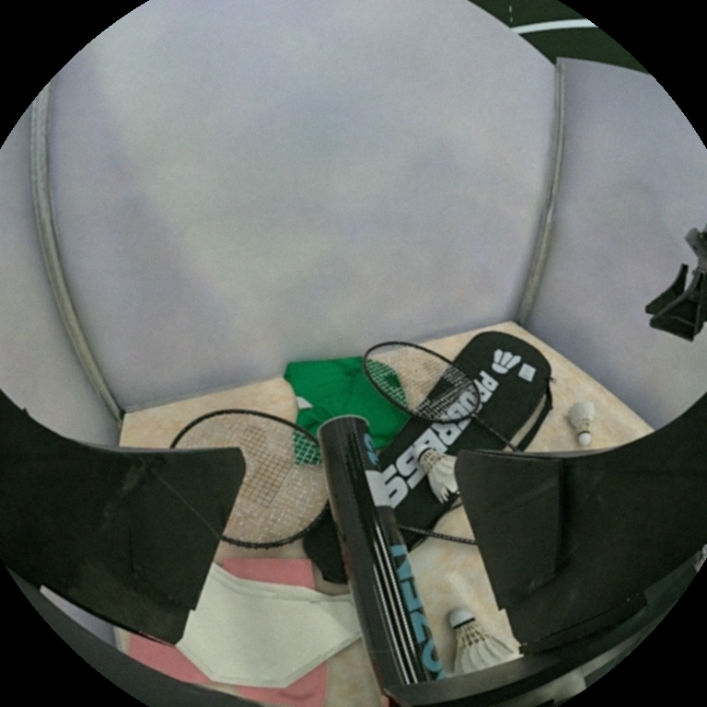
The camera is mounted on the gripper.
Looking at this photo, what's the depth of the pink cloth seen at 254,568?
0.249 m

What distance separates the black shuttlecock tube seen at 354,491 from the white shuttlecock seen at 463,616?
0.199 m

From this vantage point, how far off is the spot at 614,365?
0.574 m

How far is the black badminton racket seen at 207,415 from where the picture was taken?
0.388 m

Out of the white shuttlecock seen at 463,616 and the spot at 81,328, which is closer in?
the white shuttlecock seen at 463,616

